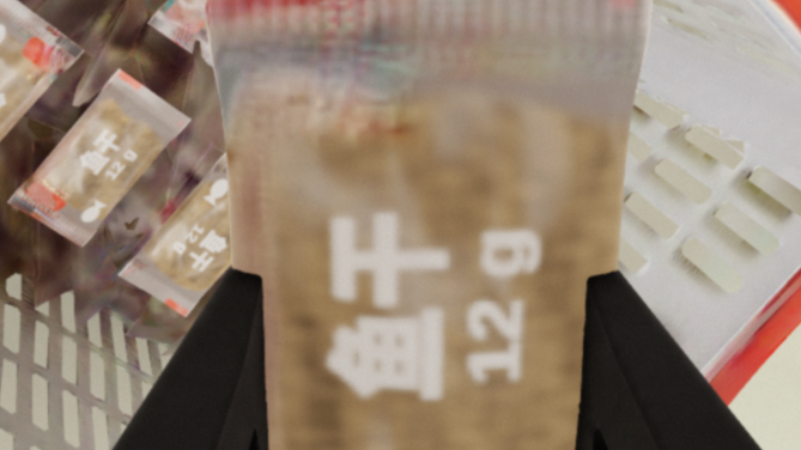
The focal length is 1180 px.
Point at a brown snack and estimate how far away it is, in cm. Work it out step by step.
Location: (117, 132)
Edges: (45, 224), (154, 94)
Size in the image = sqrt((154 - 45)**2 + (224 - 94)**2) = 170 px
Actual size ~ 7.2 cm
Depth = focal length * actual size / size in the image = 1180 * 7.2 / 170 = 50.0 cm
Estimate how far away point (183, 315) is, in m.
0.523
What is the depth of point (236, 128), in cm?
10.2
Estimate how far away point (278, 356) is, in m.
0.109
